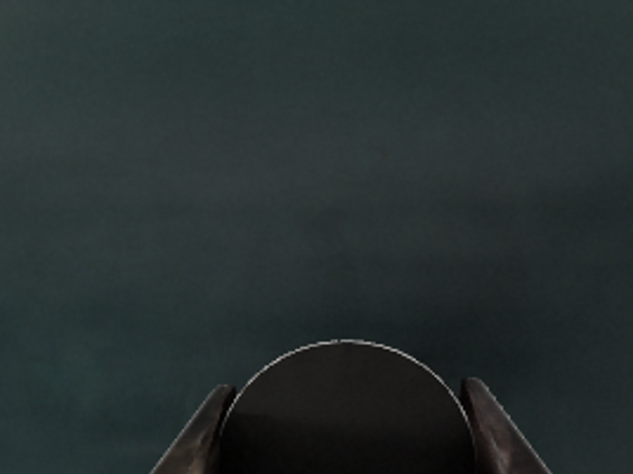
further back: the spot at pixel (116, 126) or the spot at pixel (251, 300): the spot at pixel (116, 126)
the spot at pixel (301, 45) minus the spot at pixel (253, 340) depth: 0.08 meters
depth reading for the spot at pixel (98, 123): 0.32 meters
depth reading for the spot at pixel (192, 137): 0.31 meters
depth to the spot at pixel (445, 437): 0.08 meters
